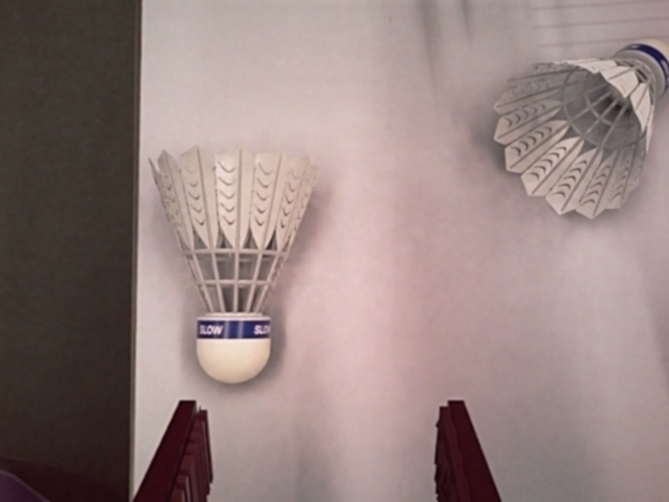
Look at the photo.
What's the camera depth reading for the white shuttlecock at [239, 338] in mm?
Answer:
232 millimeters.
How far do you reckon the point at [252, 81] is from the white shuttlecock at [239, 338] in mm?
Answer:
122 millimeters.
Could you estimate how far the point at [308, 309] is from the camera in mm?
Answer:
262 millimeters.
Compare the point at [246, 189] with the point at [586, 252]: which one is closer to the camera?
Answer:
The point at [246, 189].
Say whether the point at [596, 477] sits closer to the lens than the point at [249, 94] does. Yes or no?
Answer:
Yes.
